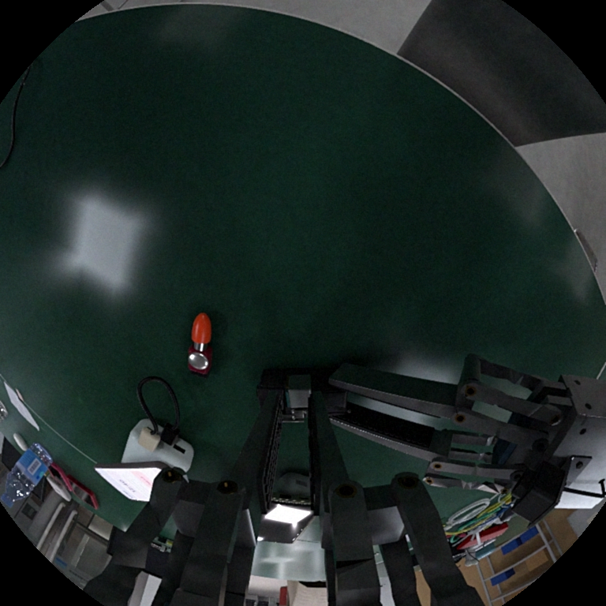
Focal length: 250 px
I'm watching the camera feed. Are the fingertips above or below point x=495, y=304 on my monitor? below
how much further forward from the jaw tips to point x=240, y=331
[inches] 1.4 inches
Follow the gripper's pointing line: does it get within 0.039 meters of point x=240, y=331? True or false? false
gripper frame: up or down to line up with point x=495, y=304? up
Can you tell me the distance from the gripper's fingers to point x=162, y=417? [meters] 0.158 meters
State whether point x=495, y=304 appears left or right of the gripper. right
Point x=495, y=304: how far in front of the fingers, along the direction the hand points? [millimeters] 30 millimeters
